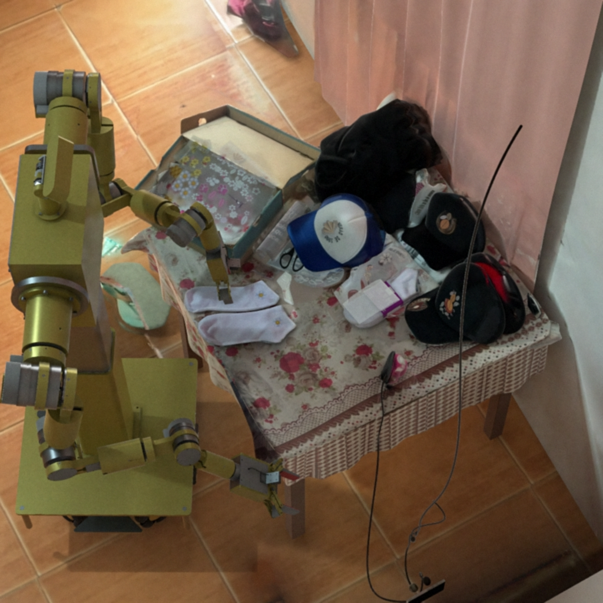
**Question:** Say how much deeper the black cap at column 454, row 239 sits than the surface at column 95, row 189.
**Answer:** It's 0.61 meters deeper.

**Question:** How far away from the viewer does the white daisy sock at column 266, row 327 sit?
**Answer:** Roughly 4.45 meters.

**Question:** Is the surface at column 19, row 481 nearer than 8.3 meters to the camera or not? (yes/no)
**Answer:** yes

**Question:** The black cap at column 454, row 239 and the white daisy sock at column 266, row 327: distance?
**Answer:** Roughly 0.57 meters.

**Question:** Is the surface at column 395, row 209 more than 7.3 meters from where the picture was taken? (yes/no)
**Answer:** no

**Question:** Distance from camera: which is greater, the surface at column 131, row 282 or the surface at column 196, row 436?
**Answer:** The surface at column 131, row 282 is further.

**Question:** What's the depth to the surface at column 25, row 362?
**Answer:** 3.62 meters.

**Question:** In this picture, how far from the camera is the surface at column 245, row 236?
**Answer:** About 4.48 meters from the camera.

